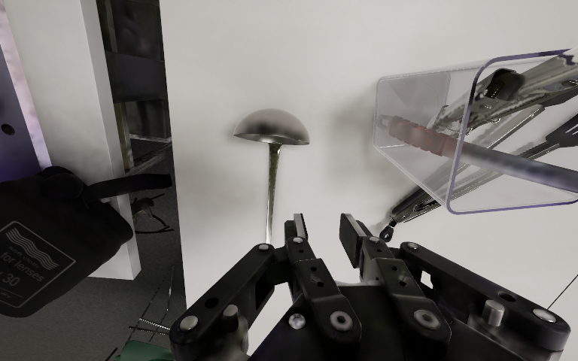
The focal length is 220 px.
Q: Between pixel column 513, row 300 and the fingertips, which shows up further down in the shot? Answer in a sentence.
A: Pixel column 513, row 300 is further down in the shot.
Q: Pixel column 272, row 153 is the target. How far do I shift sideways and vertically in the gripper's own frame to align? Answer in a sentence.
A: To center pixel column 272, row 153 on the tool axis, the gripper moves 4.1 centimetres to the left and 3.4 centimetres up.
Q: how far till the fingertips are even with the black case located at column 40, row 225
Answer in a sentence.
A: Projected onto the approach axis, the distance from the fingertips to the black case comes to 8.7 centimetres.
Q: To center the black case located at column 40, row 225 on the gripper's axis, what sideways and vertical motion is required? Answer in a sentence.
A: The in-plane displacement from the gripper axis to the black case located at column 40, row 225 amounts to 30.4 centimetres to the left and 3.7 centimetres down.
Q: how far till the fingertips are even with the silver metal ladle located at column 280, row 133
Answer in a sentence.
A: Projected onto the approach axis, the distance from the fingertips to the silver metal ladle comes to 7.1 centimetres.
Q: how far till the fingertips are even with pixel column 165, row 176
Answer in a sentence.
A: Projected onto the approach axis, the distance from the fingertips to pixel column 165, row 176 comes to 21.3 centimetres.
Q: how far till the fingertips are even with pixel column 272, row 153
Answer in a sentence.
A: Projected onto the approach axis, the distance from the fingertips to pixel column 272, row 153 comes to 15.8 centimetres.
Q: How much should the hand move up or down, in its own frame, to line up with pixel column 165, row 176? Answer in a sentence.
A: The TCP, moving up or down in gripper coordinates to center on pixel column 165, row 176, needs to go 1.2 centimetres down.
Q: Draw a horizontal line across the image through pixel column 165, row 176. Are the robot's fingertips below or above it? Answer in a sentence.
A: The robot's fingertips appear below pixel column 165, row 176 in the image.
